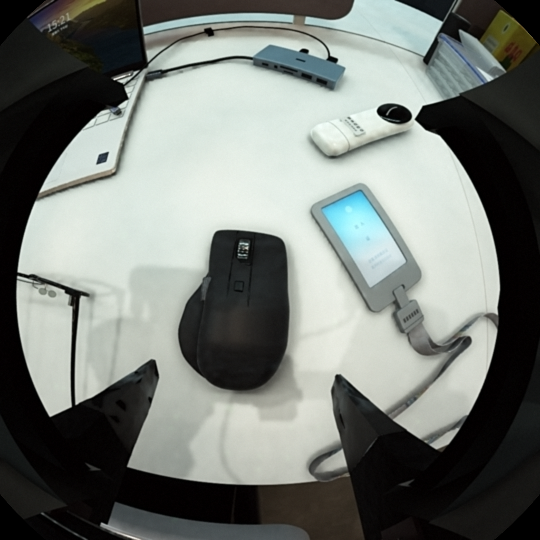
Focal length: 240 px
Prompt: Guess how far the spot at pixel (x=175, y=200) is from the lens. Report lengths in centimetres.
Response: 21.0 cm

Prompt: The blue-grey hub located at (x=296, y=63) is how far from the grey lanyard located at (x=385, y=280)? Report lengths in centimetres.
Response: 30.5 cm

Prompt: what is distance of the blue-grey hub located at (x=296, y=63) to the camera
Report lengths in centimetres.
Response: 24.6 cm

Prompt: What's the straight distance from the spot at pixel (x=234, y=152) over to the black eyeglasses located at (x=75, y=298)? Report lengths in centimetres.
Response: 19.9 cm

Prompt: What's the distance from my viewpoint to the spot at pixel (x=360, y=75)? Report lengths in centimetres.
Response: 27.5 cm

